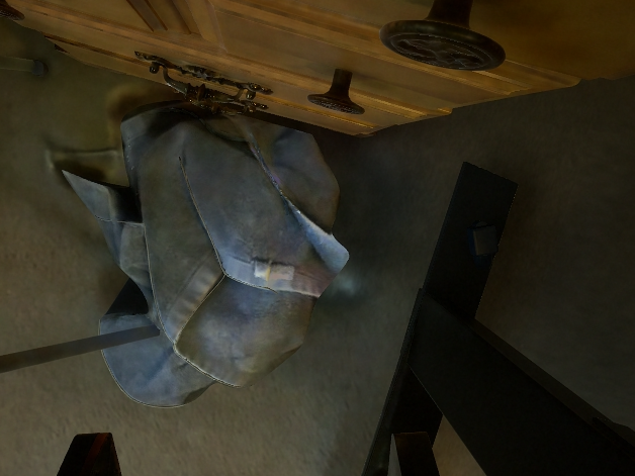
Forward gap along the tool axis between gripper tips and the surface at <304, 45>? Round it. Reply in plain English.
The axial distance from the jaws to the surface at <304, 45> is 0.20m.
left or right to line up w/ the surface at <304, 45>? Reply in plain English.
The surface at <304, 45> lies to the gripper's right.
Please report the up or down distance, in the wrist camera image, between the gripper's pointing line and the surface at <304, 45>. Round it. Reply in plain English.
In the wrist camera image, the vertical offset of the surface at <304, 45> from the gripper's pointing line is 0.04m up.
